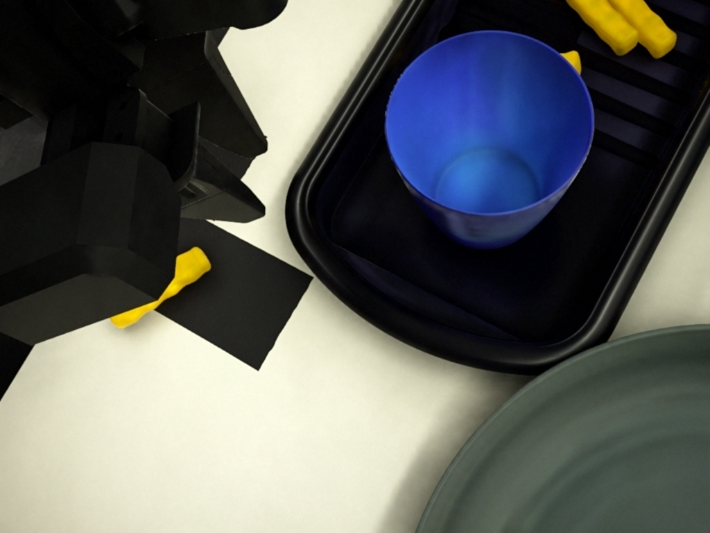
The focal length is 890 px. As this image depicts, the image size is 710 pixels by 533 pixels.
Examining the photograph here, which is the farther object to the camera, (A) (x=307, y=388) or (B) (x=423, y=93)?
(A) (x=307, y=388)

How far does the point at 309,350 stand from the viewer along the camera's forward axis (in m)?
0.408

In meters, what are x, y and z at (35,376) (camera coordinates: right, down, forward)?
(-0.152, 0.052, 0.425)

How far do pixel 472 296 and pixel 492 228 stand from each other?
0.063 meters

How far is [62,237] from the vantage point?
0.234 m

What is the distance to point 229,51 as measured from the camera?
1.511ft

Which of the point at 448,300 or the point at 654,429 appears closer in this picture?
the point at 654,429

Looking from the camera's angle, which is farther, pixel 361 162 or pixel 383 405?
pixel 361 162

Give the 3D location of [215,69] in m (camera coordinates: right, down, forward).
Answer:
(-0.051, -0.072, 0.329)

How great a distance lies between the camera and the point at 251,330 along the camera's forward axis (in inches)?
16.33

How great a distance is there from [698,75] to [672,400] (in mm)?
154

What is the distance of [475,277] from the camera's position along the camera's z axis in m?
0.403

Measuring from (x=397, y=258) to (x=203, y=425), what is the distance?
11.7 centimetres

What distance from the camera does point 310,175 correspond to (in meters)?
0.398

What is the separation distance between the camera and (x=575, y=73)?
1.110ft

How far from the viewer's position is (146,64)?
0.326 metres

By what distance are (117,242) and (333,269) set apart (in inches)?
6.32
